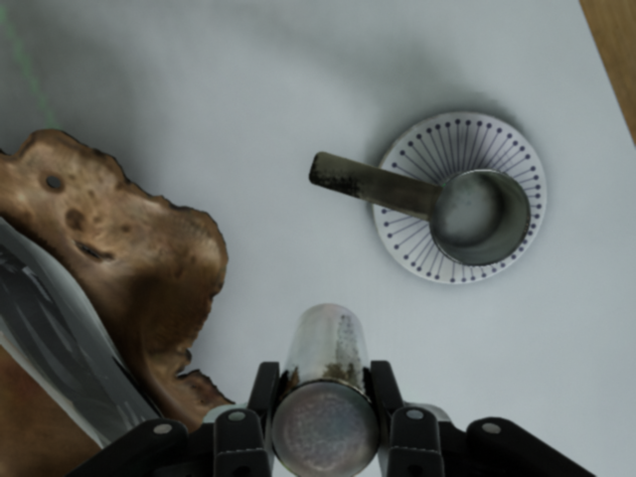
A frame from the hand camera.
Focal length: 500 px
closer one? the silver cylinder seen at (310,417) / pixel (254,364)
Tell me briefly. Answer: The nearer one is the silver cylinder seen at (310,417).
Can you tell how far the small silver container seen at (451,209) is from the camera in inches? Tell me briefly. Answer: Somewhere near 11.8 inches.
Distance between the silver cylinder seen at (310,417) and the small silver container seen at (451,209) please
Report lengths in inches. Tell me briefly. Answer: approx 7.3 inches
